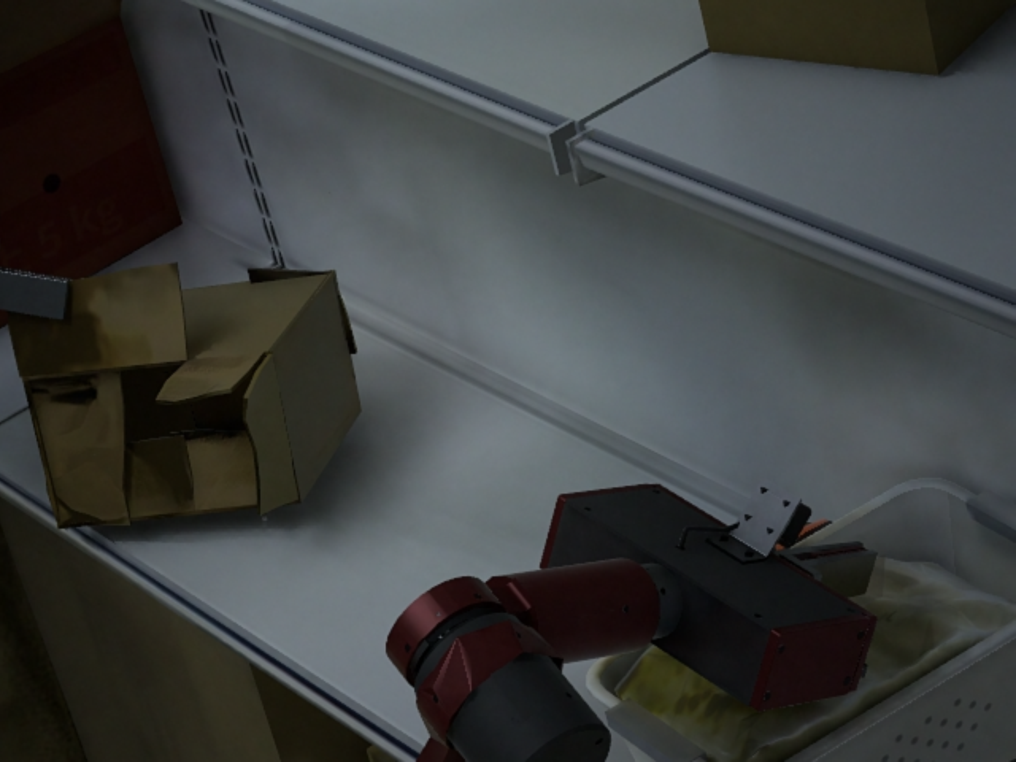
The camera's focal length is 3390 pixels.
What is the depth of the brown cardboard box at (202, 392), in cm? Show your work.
Physical size ~ 21.9 cm
Endpoints: (28, 406), (355, 380)
Size in pixels = sqrt((355 - 28)**2 + (406 - 380)**2) = 328 px
Distance from the camera = focal length * physical size / size in pixels = 3390 * 21.9 / 328 = 226.3 cm
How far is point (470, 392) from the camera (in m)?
2.29
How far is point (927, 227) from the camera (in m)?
1.30
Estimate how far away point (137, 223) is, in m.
2.58
